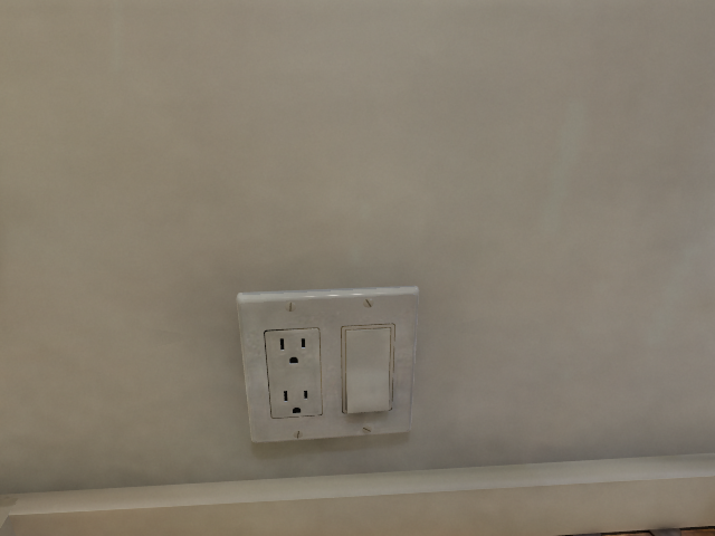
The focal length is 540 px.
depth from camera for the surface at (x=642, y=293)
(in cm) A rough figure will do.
34 cm
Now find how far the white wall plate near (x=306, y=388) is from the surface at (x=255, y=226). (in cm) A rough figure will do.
11 cm
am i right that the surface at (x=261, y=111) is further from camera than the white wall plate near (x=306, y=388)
no
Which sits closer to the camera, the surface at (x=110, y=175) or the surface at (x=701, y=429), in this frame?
the surface at (x=110, y=175)
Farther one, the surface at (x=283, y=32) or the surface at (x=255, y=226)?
the surface at (x=255, y=226)
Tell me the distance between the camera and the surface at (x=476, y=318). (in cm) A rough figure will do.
34 cm
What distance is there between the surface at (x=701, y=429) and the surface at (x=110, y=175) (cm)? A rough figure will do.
43 cm
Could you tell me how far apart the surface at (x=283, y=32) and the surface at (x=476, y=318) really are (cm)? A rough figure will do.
20 cm
